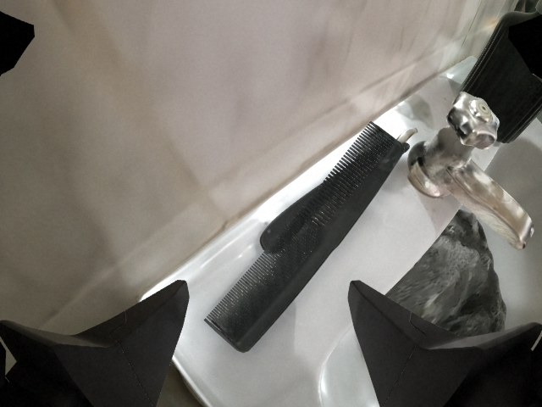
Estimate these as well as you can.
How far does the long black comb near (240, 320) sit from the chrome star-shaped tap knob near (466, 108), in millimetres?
about 172 millimetres

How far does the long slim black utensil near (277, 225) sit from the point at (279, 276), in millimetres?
about 30 millimetres

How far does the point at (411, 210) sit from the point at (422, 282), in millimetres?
about 113 millimetres

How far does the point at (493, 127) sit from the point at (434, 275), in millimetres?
about 169 millimetres

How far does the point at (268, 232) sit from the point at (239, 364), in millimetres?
about 81 millimetres

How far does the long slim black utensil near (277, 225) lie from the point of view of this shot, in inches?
about 6.0 inches

